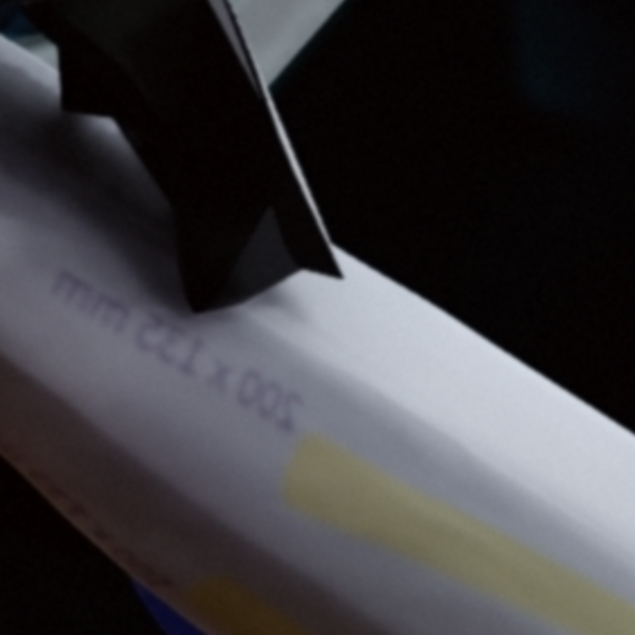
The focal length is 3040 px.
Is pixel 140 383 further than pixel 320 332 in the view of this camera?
No

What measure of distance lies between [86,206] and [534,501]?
5.2 centimetres

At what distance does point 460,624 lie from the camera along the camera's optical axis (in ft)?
0.925

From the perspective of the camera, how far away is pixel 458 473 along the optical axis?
11.43 inches

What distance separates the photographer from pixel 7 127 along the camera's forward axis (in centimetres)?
29.7

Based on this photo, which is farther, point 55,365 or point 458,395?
point 458,395

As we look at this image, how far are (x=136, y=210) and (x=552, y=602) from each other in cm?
5.6

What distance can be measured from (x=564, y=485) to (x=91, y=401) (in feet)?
0.190

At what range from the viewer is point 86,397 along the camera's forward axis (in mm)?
273

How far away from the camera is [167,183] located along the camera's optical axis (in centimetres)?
28.8

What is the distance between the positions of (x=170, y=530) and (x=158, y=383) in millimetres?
14

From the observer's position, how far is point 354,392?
290 millimetres

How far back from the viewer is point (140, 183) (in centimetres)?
31.6

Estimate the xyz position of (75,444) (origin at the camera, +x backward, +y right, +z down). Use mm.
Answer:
(-274, -22, 11)

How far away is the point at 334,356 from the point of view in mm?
295

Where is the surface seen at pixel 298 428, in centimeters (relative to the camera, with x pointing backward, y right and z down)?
(-28.2, -0.2, 1.0)

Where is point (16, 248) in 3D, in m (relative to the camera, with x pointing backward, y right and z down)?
(-0.274, -0.027, -0.006)

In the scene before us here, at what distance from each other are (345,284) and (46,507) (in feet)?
0.162

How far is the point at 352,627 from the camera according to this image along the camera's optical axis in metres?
0.281

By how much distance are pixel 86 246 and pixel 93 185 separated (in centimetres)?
1.8
